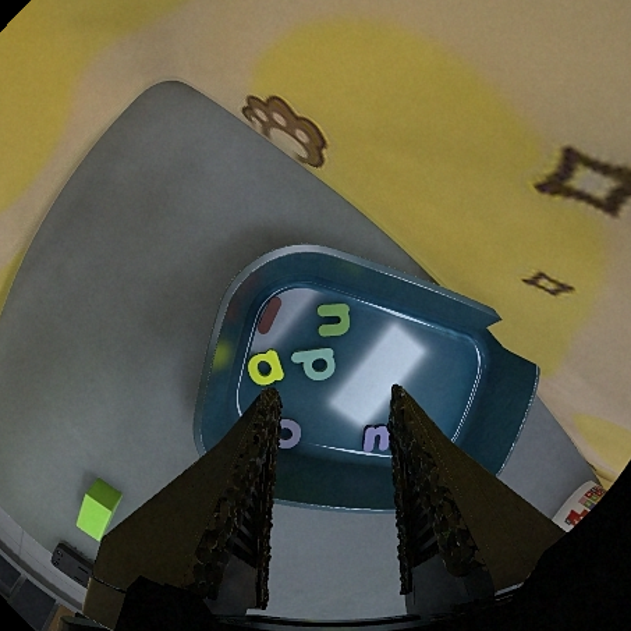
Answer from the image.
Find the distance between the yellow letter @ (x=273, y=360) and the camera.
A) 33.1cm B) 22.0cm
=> B
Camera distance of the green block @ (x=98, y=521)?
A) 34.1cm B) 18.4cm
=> B
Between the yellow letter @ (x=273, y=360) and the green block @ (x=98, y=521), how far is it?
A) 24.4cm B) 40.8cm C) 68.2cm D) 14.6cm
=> A
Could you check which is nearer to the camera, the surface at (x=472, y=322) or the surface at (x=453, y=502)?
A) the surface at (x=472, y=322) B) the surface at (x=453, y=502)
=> B
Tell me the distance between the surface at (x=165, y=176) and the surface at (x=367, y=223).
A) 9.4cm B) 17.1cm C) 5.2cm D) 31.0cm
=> B
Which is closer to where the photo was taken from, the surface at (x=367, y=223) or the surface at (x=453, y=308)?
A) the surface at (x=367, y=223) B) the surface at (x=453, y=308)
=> B
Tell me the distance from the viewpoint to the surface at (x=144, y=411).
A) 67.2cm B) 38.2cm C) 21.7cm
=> C
